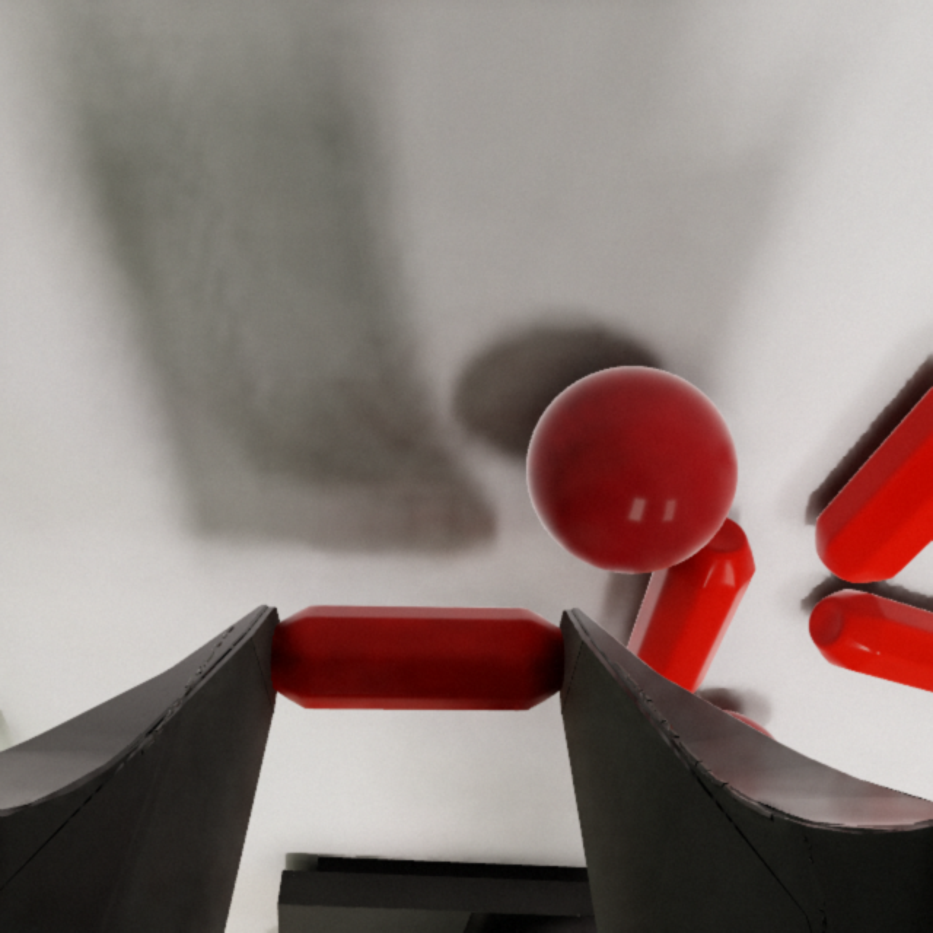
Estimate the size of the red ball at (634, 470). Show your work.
Actual size ≈ 3.2 cm
Edge pixels: (526, 470), (737, 470)
Size in the image = 737 - 526 = 211 px
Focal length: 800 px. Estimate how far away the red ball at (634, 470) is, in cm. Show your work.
Depth = focal length · actual size / size in the image = 800 · 3.2 / 211 = 12.1 cm
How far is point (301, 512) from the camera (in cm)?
16.1
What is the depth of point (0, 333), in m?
0.132
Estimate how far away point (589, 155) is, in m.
0.113
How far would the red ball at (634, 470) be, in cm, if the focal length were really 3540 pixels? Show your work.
Depth = focal length · actual size / size in the image = 3540 · 3.2 / 211 = 53.7 cm
